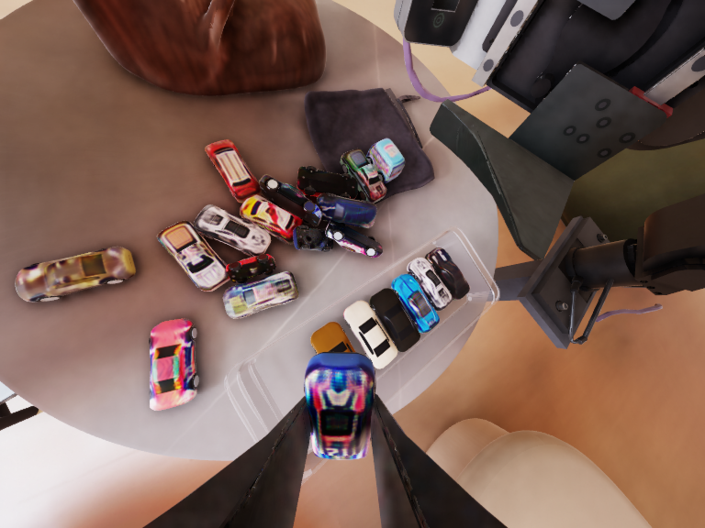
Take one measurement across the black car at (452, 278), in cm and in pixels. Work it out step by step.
Actual size ≈ 6.8 cm
Edge pixels: (433, 249), (464, 296)
Size in pixels = √((464 − 433)² + (296 − 249)²) = 56 px
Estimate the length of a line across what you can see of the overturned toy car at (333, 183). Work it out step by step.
Actual size ≈ 6.7 cm
Edge pixels: (297, 179), (357, 187)
Size in pixels = √((357 − 297)² + (187 − 179)²) = 61 px
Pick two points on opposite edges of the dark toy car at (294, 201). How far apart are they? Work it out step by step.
Actual size ≈ 6.7 cm
Edge pixels: (260, 179), (321, 218)
Size in pixels = √((321 − 260)² + (218 − 179)²) = 72 px
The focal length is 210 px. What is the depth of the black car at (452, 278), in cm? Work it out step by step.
Depth = focal length × actual size ÷ size in pixels = 210 × 6.8 ÷ 56 = 25.5 cm
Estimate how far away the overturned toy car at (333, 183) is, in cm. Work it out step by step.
Depth = focal length × actual size ÷ size in pixels = 210 × 6.7 ÷ 61 = 23.1 cm
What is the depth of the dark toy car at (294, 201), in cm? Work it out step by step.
Depth = focal length × actual size ÷ size in pixels = 210 × 6.7 ÷ 72 = 19.5 cm
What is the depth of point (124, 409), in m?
0.163
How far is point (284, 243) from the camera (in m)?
0.223
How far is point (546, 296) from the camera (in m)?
0.292
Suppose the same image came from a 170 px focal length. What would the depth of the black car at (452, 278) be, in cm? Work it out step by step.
Depth = focal length × actual size ÷ size in pixels = 170 × 6.8 ÷ 56 = 20.6 cm
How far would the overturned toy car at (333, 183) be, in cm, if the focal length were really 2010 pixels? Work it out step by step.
Depth = focal length × actual size ÷ size in pixels = 2010 × 6.7 ÷ 61 = 220.8 cm
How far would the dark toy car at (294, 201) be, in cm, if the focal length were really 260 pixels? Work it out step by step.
Depth = focal length × actual size ÷ size in pixels = 260 × 6.7 ÷ 72 = 24.2 cm
